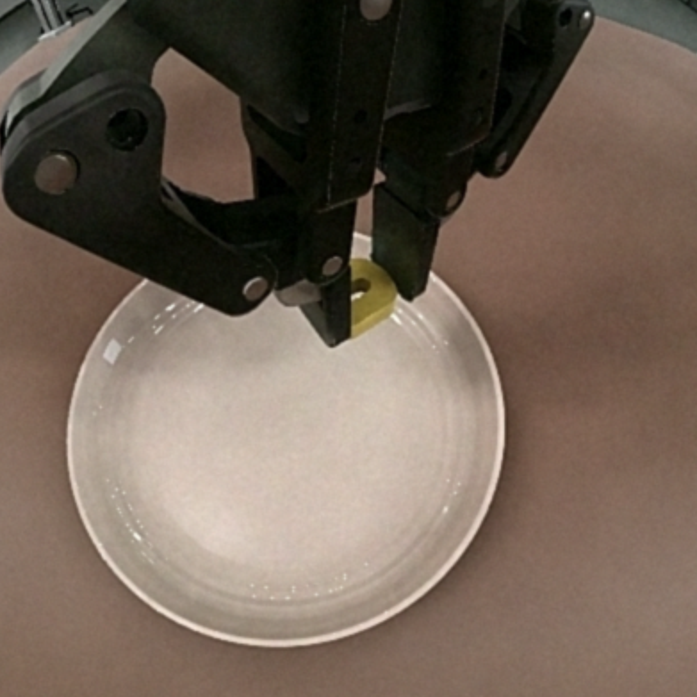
I'm checking: pixel (676, 432) further than 80 millimetres from the camera?
A. No
B. Yes
B
Which is at a greater distance from the camera, pixel (325, 480) or pixel (277, 193)?
A. pixel (325, 480)
B. pixel (277, 193)
A
Tell me how far into the scene pixel (273, 523) sits, measured from the camera.
A. 257 millimetres
B. 173 millimetres
C. 382 millimetres
D. 116 millimetres
B
the camera and pixel (131, 467) more than 98 millimetres apart?
A. No
B. Yes
B
